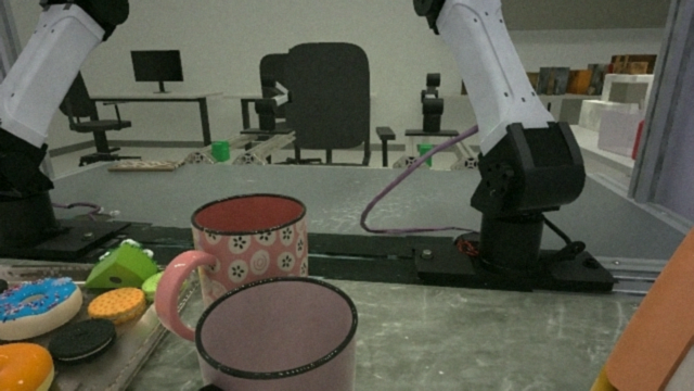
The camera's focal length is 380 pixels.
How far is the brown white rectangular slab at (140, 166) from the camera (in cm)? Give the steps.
Real size ≈ 15.5 cm
Edges: (114, 166), (181, 166)
Size in pixels = 181 − 114 = 67 px
Distance = focal length × real size ÷ size in pixels = 380 × 15.5 ÷ 67 = 87.9 cm
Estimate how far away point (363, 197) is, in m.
0.688
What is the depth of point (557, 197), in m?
0.360
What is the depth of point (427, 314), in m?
0.359
